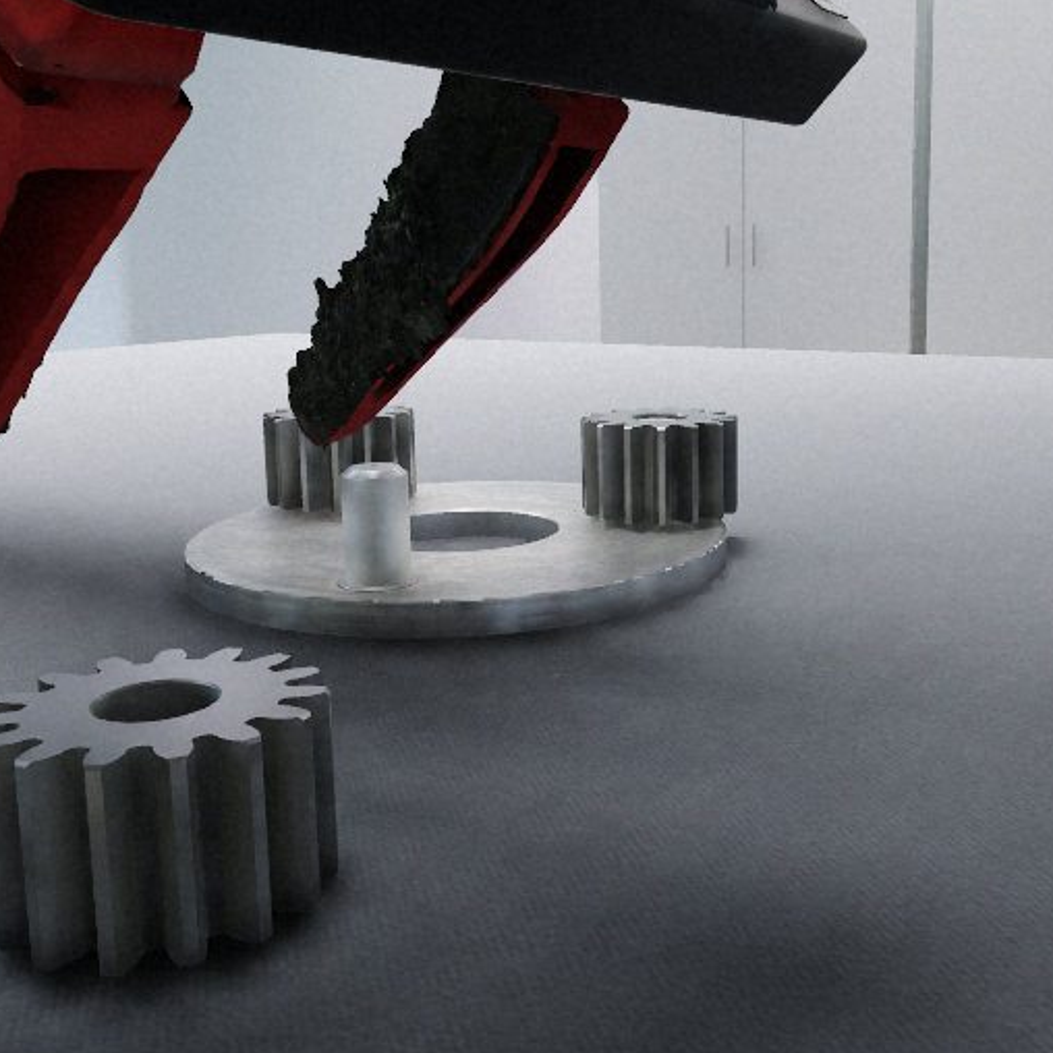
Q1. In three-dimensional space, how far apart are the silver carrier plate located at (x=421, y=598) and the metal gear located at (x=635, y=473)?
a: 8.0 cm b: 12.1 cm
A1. a: 8.0 cm

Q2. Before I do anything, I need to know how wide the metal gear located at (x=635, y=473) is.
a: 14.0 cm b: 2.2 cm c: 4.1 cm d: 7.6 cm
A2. c: 4.1 cm

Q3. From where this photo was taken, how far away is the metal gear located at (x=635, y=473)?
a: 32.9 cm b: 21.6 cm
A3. a: 32.9 cm

